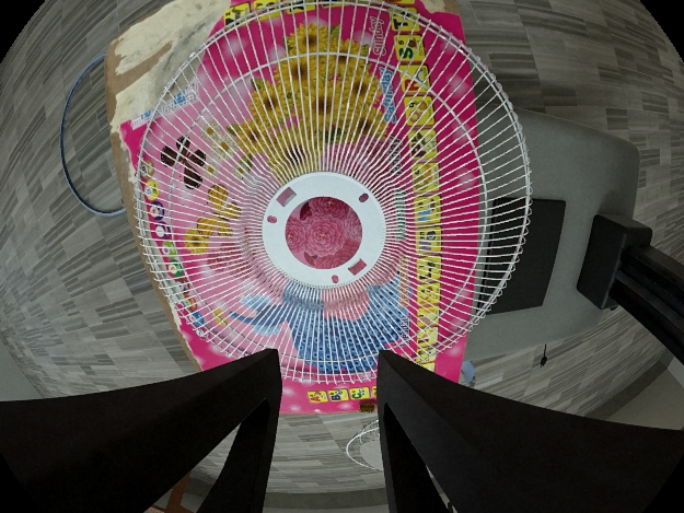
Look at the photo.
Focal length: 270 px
pixel <499, 435> camera range: 1.8 cm
the white wire fan guard seen at <306, 181> depth from viewpoint: 18.1 cm
pixel <553, 141> distance to camera: 29.4 cm
depth at pixel <187, 287>: 29.1 cm
